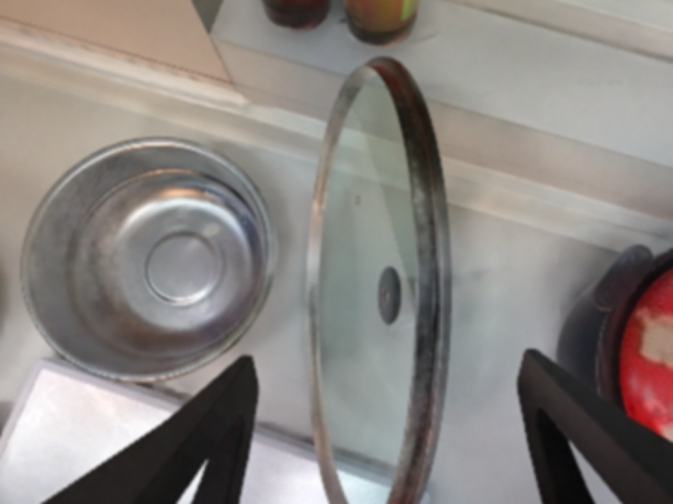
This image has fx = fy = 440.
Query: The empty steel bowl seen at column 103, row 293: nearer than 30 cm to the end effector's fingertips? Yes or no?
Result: no
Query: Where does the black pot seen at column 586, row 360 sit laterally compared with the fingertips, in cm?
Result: Just about 18.0 cm right.
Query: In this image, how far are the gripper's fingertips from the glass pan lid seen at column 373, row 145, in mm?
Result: 240 mm away.
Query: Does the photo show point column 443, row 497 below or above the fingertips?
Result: In the photo, point column 443, row 497 is below the fingertips.
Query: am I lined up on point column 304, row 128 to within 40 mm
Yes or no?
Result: no
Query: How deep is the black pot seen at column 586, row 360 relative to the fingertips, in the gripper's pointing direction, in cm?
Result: 18.9 cm ahead.
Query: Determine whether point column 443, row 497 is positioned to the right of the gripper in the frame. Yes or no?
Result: yes
